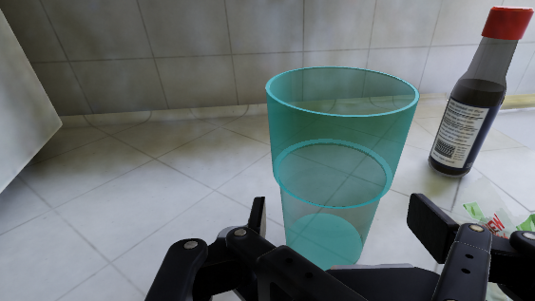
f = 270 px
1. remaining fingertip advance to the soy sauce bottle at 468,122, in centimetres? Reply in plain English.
Along where the gripper points, the separation between its tips and the soy sauce bottle at 468,122 is 11.0 centimetres.
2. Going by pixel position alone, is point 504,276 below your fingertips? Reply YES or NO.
YES.
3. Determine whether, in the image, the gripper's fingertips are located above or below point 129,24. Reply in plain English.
The gripper's fingertips appear below point 129,24 in the image.
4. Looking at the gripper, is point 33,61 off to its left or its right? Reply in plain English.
In the photo, point 33,61 is found to the left of the gripper.
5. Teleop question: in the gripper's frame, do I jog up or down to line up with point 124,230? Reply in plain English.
In the gripper frame, pointing straight at point 124,230 requires the gripper to move down.
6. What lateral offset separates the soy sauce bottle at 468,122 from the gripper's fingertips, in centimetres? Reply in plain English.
I need to move sideways to line up with the soy sauce bottle at 468,122, and the move is 15.5 centimetres to the right.
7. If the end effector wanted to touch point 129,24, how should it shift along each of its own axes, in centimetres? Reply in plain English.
The fingertips will meet point 129,24 after a gripper-frame move of 23.3 centimetres to the left, 13.8 centimetres up and 25.3 centimetres forward.
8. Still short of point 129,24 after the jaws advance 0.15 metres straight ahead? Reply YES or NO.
YES
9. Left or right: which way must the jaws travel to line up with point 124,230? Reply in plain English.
Aligning the TCP with point 124,230 requires a shift to the left.
